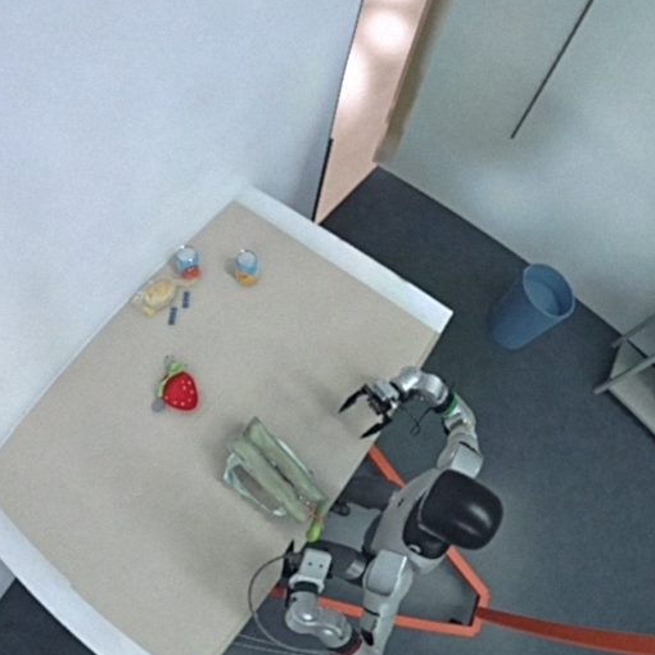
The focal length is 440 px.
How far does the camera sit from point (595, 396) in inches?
85.88

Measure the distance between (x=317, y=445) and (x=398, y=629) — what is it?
1.119m

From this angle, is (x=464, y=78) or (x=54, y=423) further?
(x=464, y=78)

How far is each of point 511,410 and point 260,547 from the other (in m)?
1.571

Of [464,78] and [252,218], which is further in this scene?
[464,78]

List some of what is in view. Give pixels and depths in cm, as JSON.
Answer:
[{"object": "red strawberry plush keychain", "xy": [180, 392], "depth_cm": 102.5}, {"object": "yellow bread", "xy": [153, 293], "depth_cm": 112.7}, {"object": "blue bin", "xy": [543, 283], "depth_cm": 207.5}, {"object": "green pouch", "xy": [252, 436], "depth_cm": 90.2}]

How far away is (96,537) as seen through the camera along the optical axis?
87.3 centimetres

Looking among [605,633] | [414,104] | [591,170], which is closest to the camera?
[605,633]

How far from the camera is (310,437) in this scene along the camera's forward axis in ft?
3.549

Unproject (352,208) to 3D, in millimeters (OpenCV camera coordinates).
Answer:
(144, -690, 2471)

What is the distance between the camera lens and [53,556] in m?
0.825

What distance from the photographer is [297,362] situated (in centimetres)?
116.7

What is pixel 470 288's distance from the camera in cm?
235.6

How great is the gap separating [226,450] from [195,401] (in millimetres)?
143

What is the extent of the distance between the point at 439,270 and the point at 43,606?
2593 mm

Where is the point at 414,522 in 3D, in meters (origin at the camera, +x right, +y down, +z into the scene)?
(0.161, 0.365, 0.753)

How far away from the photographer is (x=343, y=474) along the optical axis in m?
1.052

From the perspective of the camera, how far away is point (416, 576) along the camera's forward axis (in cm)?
163.7
